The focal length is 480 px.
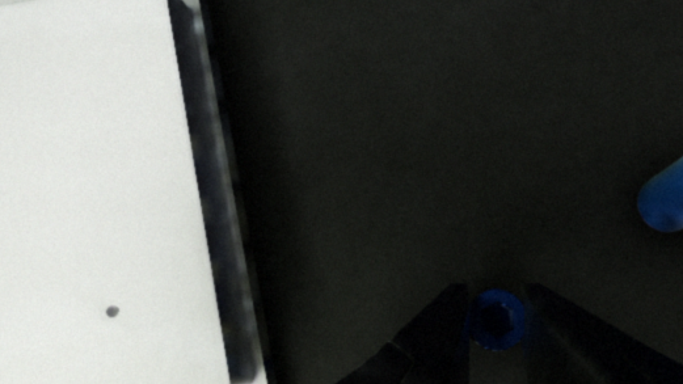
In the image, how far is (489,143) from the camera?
131mm

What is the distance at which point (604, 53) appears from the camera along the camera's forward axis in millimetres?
130

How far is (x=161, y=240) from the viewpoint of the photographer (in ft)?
0.40

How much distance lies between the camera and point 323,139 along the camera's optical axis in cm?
14.3

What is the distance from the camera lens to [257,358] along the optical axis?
0.12 m

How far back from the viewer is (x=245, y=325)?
0.13 meters

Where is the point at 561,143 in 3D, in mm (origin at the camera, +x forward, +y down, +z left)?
(126, -14, -63)

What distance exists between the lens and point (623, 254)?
115mm

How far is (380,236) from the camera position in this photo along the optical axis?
0.432ft

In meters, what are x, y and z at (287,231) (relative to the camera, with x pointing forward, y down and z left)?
(0.138, 0.011, 0.012)

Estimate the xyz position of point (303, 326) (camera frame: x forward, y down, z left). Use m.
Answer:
(0.130, 0.036, 0.008)

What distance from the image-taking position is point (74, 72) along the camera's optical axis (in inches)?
5.48

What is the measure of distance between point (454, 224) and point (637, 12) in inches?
3.38

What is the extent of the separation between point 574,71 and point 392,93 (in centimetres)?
5.4
